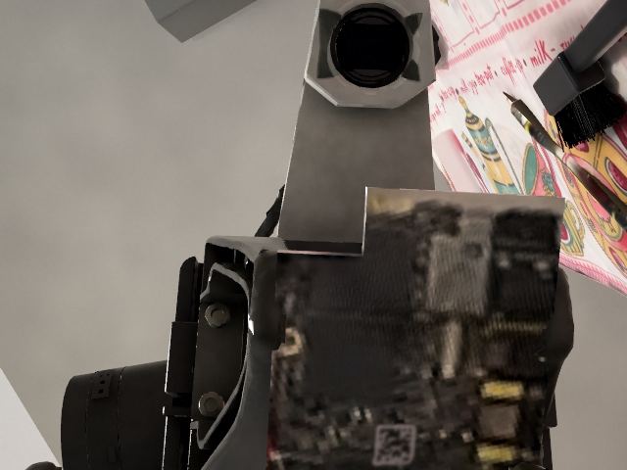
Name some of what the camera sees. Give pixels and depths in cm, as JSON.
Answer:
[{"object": "black cleaning brush", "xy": [574, 102], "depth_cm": 29.1}]

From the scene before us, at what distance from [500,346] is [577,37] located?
193mm

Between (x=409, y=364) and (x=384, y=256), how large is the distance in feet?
0.055

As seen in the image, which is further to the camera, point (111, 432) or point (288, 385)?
point (111, 432)

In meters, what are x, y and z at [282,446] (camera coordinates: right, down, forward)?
(-0.005, 0.032, 0.106)

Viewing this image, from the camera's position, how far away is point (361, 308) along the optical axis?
104 millimetres

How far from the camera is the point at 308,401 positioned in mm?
105

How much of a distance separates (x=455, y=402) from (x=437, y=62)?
17.61 inches

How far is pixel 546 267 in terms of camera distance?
0.339 ft

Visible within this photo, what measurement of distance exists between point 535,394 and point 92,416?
18.2 centimetres

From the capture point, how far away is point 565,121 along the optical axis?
1.022 feet

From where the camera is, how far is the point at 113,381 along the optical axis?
10.11 inches

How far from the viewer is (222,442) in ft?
0.439

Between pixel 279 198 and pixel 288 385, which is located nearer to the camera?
pixel 288 385

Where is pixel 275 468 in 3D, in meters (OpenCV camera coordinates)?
(-0.006, 0.035, 0.107)

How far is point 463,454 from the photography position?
10.7 centimetres

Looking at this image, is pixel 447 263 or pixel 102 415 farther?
pixel 102 415

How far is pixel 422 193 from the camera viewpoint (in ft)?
0.335
